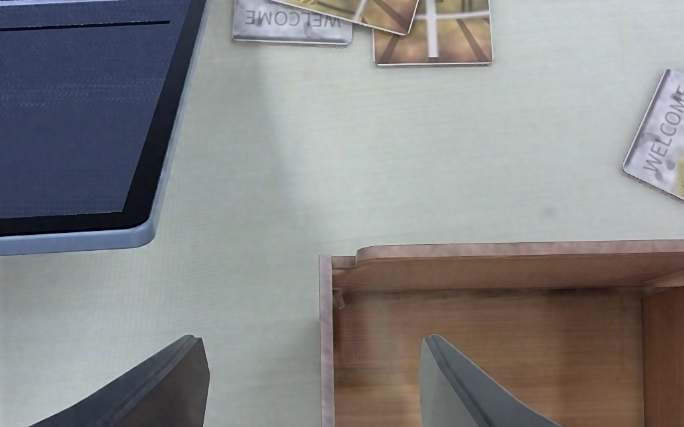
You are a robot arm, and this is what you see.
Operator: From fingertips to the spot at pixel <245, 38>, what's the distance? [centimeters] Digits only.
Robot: 24.1
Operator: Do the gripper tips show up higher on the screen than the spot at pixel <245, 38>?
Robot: no
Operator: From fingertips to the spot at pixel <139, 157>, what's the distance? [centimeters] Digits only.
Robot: 6.7
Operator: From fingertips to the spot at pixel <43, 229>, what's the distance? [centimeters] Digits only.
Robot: 5.7
